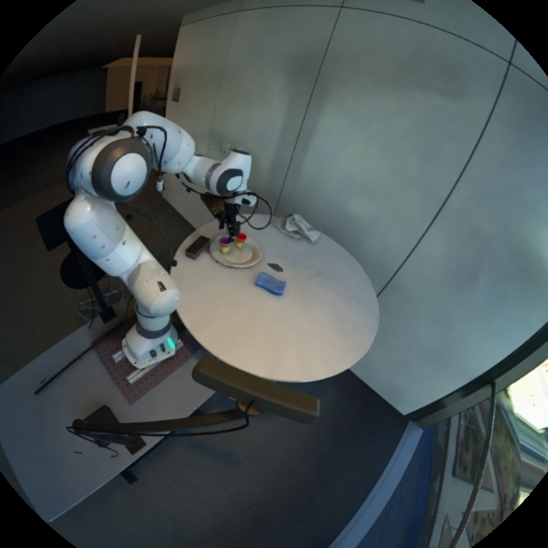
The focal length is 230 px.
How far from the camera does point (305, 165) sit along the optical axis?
1.421 meters

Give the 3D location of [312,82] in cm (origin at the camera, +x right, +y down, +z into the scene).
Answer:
(23.8, -119.3, 109.2)

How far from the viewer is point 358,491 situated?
1126mm

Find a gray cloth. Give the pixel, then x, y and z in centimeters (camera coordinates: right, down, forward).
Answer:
(298,224), at (12.6, -25.3, 116.7)

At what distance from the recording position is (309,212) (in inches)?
61.74

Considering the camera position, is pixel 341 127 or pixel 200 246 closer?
pixel 200 246

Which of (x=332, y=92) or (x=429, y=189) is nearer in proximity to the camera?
(x=429, y=189)

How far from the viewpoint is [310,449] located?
135.3cm

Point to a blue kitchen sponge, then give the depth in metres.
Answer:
(275, 287), 0.878 metres

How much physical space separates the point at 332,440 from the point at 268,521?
80.0 centimetres

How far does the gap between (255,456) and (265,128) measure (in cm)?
233.9

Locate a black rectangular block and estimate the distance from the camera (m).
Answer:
(197, 244), 0.921 m

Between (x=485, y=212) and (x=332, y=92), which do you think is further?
(x=332, y=92)

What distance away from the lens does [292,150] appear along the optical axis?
143.0 cm

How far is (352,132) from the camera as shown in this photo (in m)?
1.112

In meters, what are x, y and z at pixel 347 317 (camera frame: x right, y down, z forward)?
(0.292, 0.172, 0.888)

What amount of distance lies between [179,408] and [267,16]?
2.390 meters

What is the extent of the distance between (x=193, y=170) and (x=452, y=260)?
4.295ft

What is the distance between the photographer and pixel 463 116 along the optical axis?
0.665 meters

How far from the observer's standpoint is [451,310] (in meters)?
1.111
